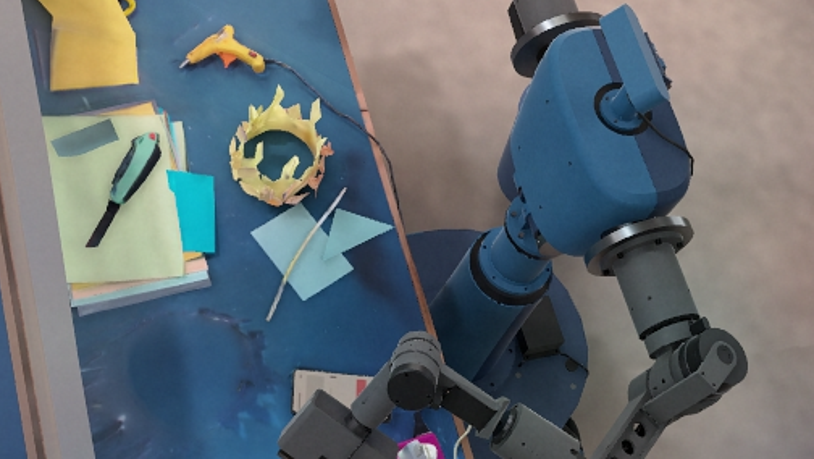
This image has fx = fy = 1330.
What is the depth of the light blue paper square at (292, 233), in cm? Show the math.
Physical size ≈ 10.4 cm
Opposite edges: (266, 254), (313, 218)
Size in the image = √((313 − 266)² + (254 − 218)²) = 59 px
Distance from the camera = focal length × physical size ÷ size in the image = 1330 × 10.4 ÷ 59 = 234.4 cm
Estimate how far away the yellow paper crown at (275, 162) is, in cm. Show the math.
Physical size ≈ 17.4 cm
Opposite edges: (260, 200), (299, 106)
Size in the image = √((299 − 260)² + (200 − 106)²) = 102 px
Distance from the camera = focal length × physical size ÷ size in the image = 1330 × 17.4 ÷ 102 = 226.9 cm
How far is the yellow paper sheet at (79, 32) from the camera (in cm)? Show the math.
Physical size ≈ 13.4 cm
Opposite edges: (51, 40), (127, 20)
Size in the image = √((127 − 51)² + (40 − 20)²) = 79 px
Distance from the camera = focal length × physical size ÷ size in the image = 1330 × 13.4 ÷ 79 = 225.6 cm
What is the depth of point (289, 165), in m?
2.17
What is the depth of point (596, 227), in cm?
195.6
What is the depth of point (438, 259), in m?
2.81
